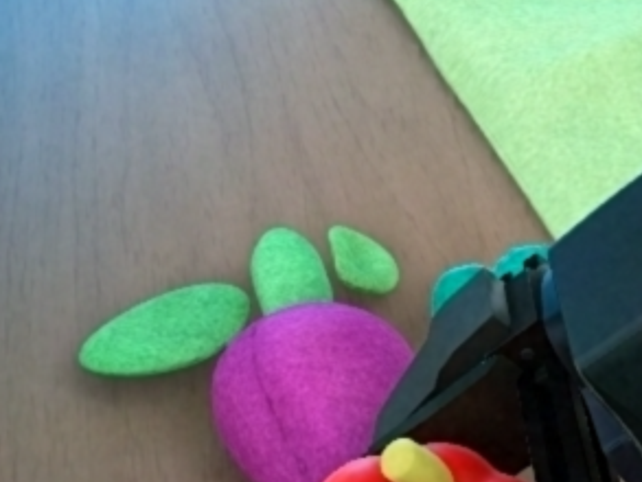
Please report the distance between the lens and the purple plush turnip located at x=290, y=430.
Answer:
30.2 cm.
Which one is deeper in the image, point x=112, y=145 or point x=169, y=312?
Answer:
Point x=112, y=145.
Depth reading at point x=141, y=163?
Answer:
44.3 cm.
